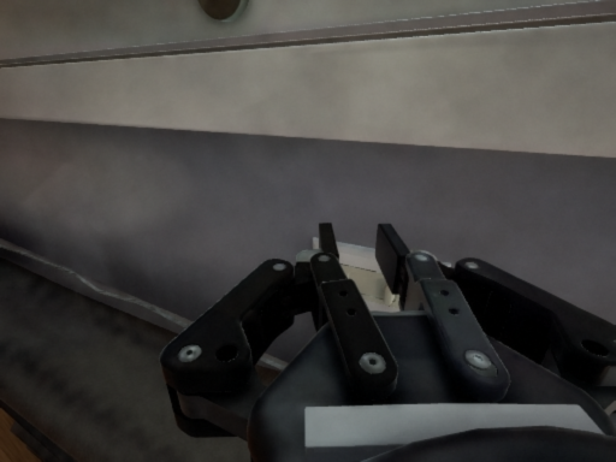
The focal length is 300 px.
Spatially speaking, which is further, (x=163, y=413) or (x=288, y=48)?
(x=163, y=413)

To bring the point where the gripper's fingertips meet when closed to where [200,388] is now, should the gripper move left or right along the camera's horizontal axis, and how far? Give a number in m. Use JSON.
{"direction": "left", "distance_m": 0.053}

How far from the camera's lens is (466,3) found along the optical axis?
0.241m

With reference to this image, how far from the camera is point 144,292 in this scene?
47.0cm

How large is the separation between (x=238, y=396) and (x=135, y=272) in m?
0.450

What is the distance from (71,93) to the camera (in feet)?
1.047

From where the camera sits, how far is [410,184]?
0.748 feet

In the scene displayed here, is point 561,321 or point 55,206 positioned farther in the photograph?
point 55,206

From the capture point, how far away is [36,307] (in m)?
0.549

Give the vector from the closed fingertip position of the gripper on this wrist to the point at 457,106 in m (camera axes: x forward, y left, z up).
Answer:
(-0.001, -0.059, 0.075)

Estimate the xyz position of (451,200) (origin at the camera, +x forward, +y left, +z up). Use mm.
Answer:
(220, -104, 22)

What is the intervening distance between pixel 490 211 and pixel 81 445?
0.475m

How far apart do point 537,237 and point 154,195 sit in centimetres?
37.7

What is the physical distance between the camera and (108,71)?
0.283 metres

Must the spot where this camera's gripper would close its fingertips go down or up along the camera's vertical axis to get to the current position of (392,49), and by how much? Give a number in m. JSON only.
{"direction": "up", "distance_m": 0.109}

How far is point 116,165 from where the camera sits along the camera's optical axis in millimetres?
371

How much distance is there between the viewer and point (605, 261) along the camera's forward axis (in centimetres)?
19.5

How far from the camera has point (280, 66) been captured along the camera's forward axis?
0.208 meters

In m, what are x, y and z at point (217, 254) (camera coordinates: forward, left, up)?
(0.358, 0.107, -0.028)

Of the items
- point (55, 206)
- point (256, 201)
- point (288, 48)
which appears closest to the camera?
point (288, 48)

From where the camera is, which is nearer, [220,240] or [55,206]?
[220,240]

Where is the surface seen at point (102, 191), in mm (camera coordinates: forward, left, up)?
(407, 275, 52)

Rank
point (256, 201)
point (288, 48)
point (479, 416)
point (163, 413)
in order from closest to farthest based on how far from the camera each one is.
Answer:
point (479, 416)
point (288, 48)
point (256, 201)
point (163, 413)

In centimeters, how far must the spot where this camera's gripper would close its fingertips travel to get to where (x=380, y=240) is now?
1.7

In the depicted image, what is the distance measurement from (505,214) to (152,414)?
0.428 meters

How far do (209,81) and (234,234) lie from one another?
153 millimetres

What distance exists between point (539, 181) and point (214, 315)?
0.688 feet
